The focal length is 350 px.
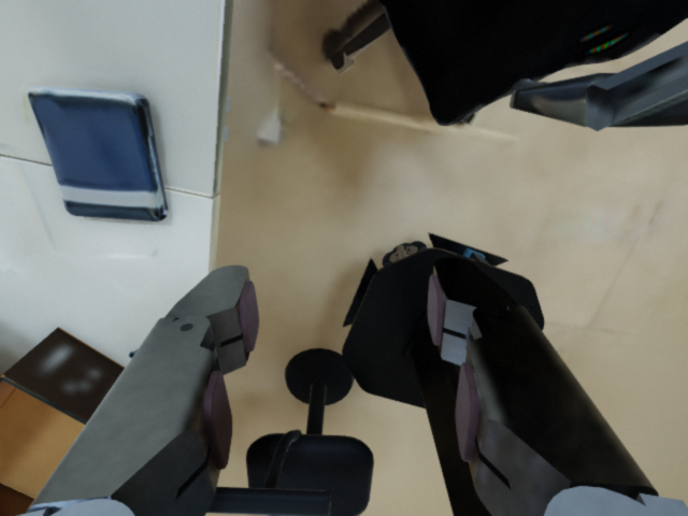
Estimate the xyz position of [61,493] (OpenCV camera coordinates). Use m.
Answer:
(-0.064, 0.054, 0.081)

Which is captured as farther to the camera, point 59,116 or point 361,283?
point 361,283

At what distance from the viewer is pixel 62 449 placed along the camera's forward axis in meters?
0.513

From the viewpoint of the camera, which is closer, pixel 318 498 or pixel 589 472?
pixel 589 472

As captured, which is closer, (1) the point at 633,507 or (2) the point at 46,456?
(1) the point at 633,507

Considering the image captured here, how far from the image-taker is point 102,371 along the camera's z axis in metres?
0.430

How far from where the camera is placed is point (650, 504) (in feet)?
0.244

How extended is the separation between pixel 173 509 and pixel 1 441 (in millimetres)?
632

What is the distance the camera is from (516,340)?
0.412 feet

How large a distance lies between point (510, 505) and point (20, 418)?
0.645 metres

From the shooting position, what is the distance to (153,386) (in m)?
0.111

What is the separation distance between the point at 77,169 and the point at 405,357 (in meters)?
0.911

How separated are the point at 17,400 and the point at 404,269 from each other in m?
0.773

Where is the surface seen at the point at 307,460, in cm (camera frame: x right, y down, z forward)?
(-9.7, 54.8, 95.7)

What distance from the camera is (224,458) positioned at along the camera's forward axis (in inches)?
4.58

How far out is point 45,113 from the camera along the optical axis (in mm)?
306

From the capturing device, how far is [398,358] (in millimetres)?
1057
